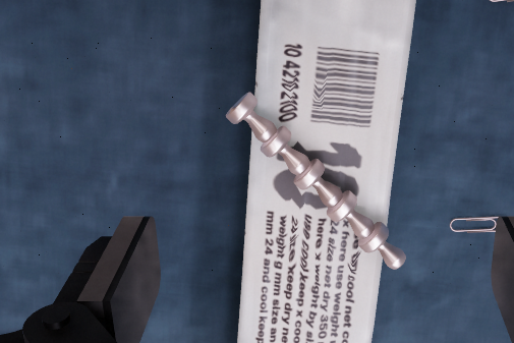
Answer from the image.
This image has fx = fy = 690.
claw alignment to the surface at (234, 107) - Left: 2.9cm, then up: 1.7cm
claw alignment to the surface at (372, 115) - Right: 1.5cm, then up: 1.2cm
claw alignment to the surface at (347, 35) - Right: 0.7cm, then up: 3.8cm
